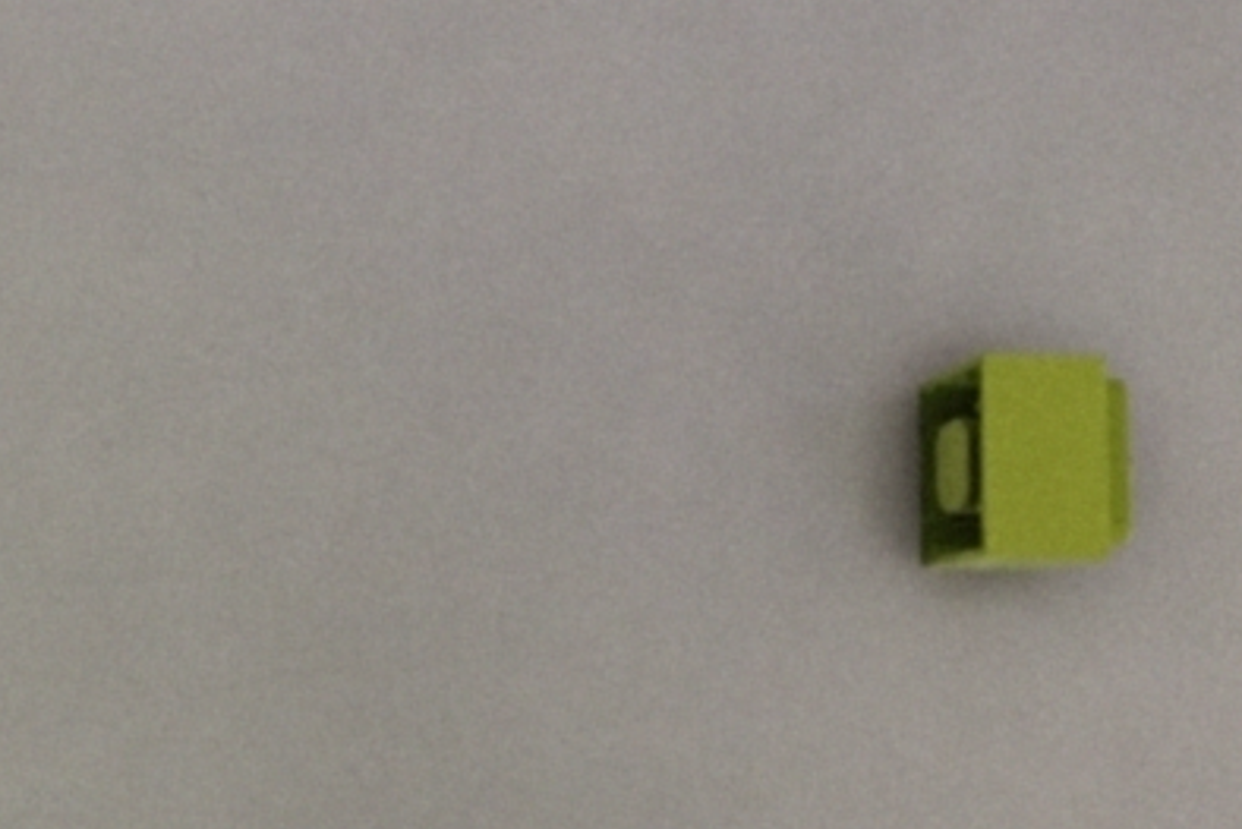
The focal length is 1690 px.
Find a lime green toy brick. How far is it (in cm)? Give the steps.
Pixel: (997, 430)
Endpoints: (1024, 353), (1024, 569)
Span in pixels = 569 − 353 = 216 px
True span ≈ 3.5 cm
Distance = focal length × true span / span in pixels = 1690 × 3.5 / 216 = 27.4 cm
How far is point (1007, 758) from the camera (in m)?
0.288
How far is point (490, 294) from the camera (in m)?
0.295
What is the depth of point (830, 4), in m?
0.300
